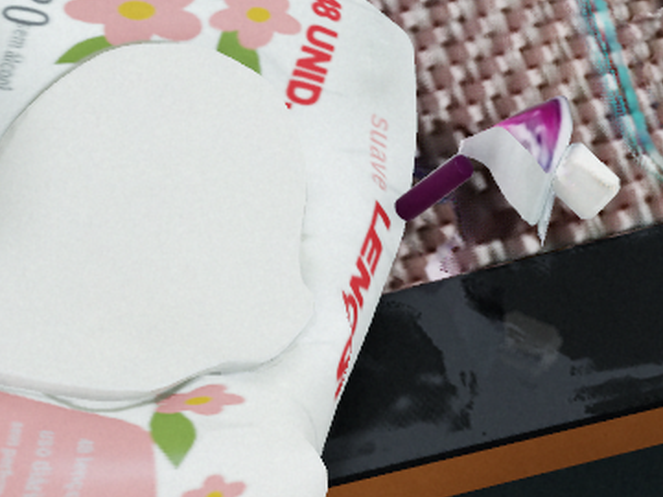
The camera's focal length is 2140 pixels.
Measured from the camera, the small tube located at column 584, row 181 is 519mm away.
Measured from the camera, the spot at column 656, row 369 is 543mm away.
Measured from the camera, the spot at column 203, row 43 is 569mm away.
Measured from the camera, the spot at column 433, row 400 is 531mm away.
